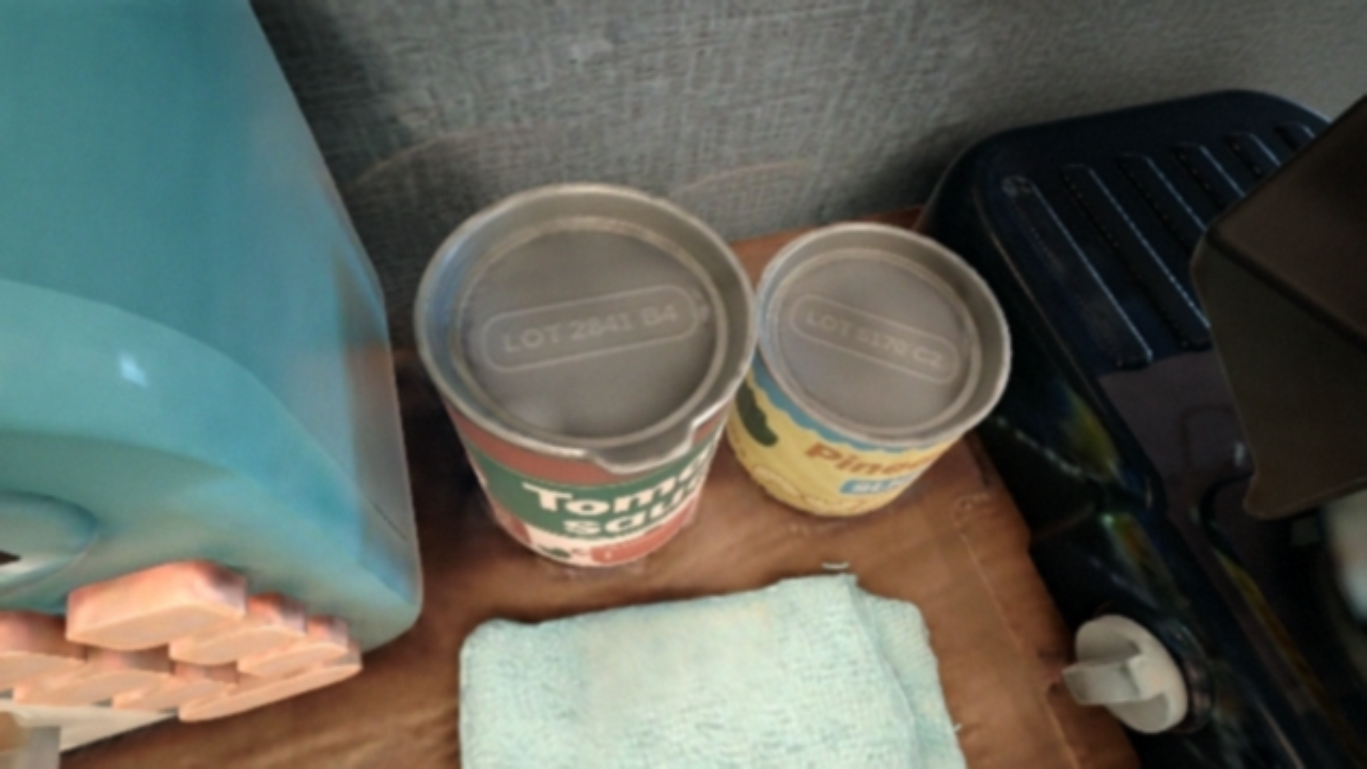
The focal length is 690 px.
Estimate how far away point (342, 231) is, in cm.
15.5
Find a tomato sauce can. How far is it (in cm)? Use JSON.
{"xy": [577, 359], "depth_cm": 13.9}
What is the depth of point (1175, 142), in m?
0.235
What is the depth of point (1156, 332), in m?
0.196
